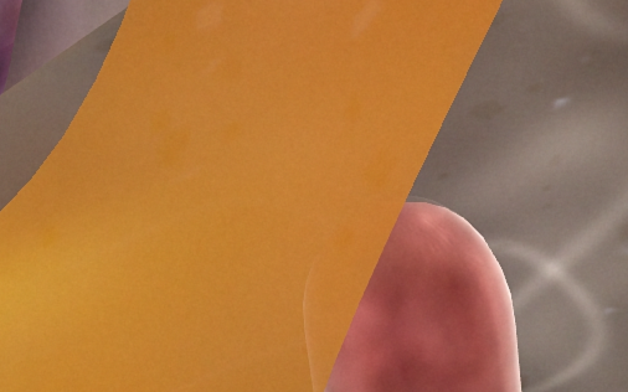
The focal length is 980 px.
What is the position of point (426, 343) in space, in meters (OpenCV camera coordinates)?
(0.016, 0.020, 0.135)

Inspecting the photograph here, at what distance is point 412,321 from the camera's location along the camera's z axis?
135 millimetres

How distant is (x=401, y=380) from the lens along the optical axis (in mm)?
136

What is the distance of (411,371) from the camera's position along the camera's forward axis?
0.14 metres

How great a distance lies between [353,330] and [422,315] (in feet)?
0.03

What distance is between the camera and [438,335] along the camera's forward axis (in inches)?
5.30

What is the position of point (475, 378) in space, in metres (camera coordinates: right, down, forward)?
(0.023, 0.026, 0.137)

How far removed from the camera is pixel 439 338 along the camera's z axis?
0.14m

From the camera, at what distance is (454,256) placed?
138mm

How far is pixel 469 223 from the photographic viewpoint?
0.15m

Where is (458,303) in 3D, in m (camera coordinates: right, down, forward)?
(0.020, 0.015, 0.136)

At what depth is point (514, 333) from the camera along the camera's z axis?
0.478 feet

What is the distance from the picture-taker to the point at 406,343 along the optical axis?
0.443 feet
